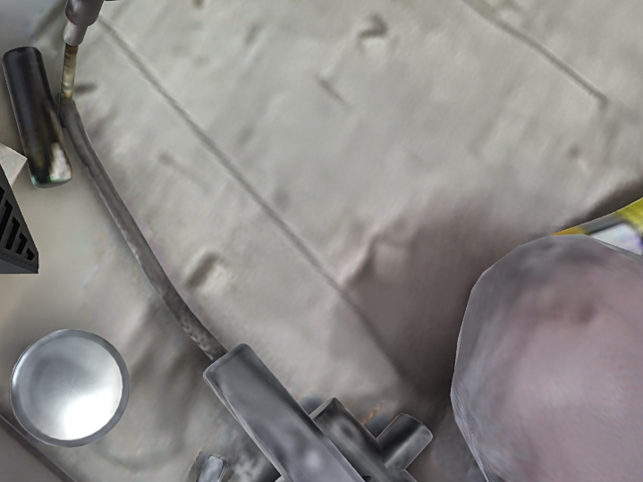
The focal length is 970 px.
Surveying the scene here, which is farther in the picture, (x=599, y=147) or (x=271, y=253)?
(x=599, y=147)

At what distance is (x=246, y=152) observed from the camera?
12.94 inches

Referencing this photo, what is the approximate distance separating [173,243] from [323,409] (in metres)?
0.073

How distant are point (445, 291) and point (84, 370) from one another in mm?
141

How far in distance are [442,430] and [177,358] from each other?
9.5cm

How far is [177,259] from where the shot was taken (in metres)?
0.316

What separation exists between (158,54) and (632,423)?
0.191 m

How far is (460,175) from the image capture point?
350mm

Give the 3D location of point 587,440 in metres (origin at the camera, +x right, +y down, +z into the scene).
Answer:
(0.076, 0.057, 0.279)

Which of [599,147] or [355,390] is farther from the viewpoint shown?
[599,147]

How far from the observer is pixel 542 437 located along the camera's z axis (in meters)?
0.275

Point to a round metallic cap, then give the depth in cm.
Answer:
(83, 393), 24.9 cm

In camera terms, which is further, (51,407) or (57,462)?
(57,462)

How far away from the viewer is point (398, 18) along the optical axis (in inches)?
13.89

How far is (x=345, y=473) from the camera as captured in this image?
0.277m

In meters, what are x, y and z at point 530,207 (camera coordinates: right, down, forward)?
(0.077, -0.012, 0.356)

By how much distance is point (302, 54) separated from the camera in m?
0.340

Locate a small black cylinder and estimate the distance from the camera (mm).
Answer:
[35, 97], 298 mm

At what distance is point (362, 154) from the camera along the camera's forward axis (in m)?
0.341
